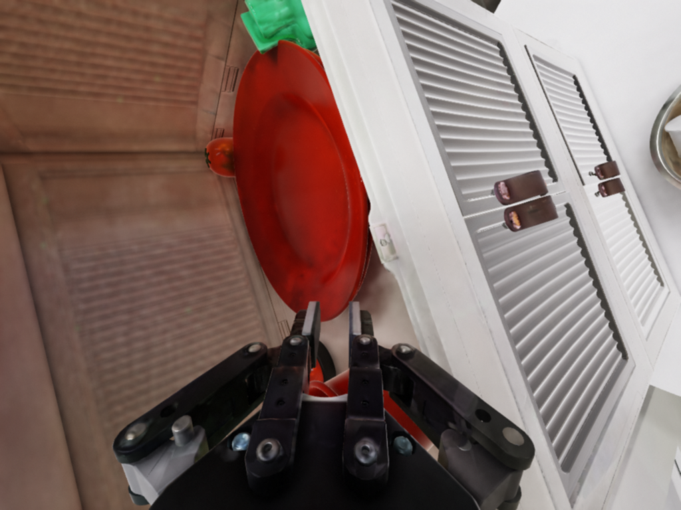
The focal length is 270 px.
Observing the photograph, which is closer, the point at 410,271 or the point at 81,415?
the point at 410,271

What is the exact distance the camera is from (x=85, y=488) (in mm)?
258

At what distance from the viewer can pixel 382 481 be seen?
6.9 cm

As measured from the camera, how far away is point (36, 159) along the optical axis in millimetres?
297

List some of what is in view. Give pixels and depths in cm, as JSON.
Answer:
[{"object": "toy tomato", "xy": [215, 153], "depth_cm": 34.8}]

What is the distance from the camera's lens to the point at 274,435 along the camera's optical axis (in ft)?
0.25

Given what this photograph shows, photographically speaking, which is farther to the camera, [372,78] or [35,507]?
[35,507]

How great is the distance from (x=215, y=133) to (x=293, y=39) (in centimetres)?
20.3

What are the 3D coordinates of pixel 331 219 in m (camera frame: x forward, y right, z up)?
(0.260, -0.009, 0.034)

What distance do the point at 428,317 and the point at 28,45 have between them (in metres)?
0.35

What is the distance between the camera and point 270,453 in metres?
0.07

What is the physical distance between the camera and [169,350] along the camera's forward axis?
0.32 meters

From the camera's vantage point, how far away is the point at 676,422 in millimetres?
827

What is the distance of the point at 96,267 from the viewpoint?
307mm

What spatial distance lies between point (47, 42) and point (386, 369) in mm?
337

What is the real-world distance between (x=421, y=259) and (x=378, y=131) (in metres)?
0.08

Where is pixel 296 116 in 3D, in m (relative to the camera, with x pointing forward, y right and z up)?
(0.264, -0.043, 0.134)

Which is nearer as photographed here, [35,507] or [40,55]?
[35,507]
